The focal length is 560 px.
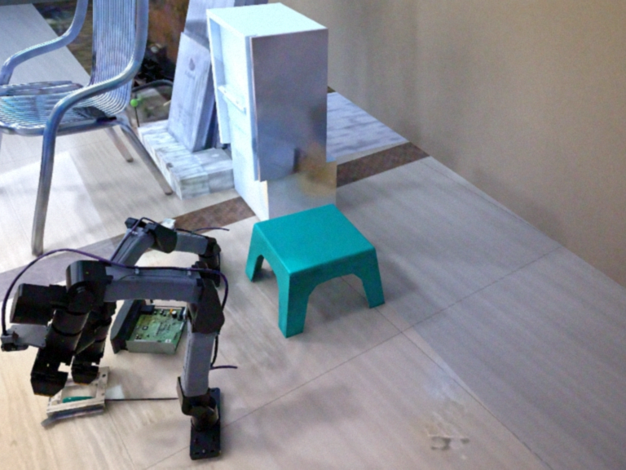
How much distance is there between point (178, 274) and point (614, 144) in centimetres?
141.2

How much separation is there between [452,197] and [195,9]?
4.509ft

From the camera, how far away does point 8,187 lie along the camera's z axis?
2.37 metres

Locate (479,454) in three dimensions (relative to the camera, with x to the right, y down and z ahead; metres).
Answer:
(0.405, 0.533, 1.345)

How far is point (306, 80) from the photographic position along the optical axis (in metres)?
1.83

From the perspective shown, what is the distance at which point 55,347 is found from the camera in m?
1.11

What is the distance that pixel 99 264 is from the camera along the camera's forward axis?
109.6 cm

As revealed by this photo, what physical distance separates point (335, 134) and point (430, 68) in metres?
0.59

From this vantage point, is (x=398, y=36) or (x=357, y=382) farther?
(x=398, y=36)

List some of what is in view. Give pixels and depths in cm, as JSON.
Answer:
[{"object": "metal chair", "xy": [114, 33], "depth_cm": 206.7}, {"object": "tall white box", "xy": [266, 39], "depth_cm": 169.4}, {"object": "grey rectangular slab", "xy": [196, 115], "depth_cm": 239.5}]

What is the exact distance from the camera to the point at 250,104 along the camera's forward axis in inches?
70.73

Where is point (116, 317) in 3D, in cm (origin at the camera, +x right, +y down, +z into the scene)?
(-56.1, 23.8, 166.0)

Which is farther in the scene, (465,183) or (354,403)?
(465,183)

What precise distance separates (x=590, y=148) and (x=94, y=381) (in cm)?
167.1

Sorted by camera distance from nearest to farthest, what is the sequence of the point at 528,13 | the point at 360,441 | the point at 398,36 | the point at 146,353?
the point at 360,441, the point at 146,353, the point at 528,13, the point at 398,36

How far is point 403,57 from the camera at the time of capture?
2.62 metres

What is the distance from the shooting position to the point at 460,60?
226.9cm

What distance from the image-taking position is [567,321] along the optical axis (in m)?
1.72
